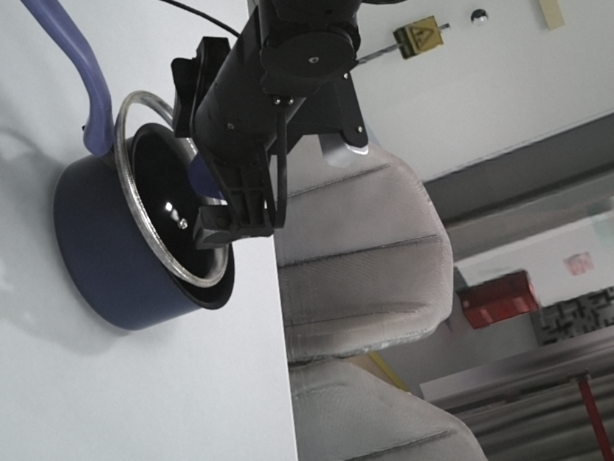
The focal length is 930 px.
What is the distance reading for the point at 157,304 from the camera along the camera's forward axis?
2.447 ft

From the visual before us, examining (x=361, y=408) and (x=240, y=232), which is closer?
(x=240, y=232)

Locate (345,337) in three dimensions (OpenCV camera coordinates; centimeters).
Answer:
(5.5, 15.4, 134.9)

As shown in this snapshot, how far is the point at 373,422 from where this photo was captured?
4.327 ft

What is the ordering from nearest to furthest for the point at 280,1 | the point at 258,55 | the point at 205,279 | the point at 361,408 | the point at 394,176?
the point at 280,1 < the point at 258,55 < the point at 205,279 < the point at 361,408 < the point at 394,176

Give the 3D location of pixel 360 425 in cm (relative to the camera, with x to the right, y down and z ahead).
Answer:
(7.5, 27.4, 132.0)

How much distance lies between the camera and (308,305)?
1505mm

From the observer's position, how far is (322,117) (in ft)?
2.105

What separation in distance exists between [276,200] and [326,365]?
1.311ft

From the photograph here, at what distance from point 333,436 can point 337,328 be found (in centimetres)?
17.4

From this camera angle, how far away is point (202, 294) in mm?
824

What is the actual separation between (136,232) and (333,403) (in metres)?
0.671

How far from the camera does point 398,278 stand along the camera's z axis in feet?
4.945

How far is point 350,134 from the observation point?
2.153 ft

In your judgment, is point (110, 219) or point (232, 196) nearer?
point (232, 196)

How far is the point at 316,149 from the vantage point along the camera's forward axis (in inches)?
63.10

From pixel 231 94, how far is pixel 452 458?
0.867 metres

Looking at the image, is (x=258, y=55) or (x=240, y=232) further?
(x=240, y=232)

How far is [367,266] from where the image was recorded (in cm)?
154.0

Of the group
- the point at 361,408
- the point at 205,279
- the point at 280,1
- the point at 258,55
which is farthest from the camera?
the point at 361,408

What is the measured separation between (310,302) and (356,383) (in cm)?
23.3

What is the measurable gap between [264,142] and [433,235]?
3.190 ft

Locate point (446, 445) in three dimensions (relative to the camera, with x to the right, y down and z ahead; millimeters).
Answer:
(195, 301, 1317)
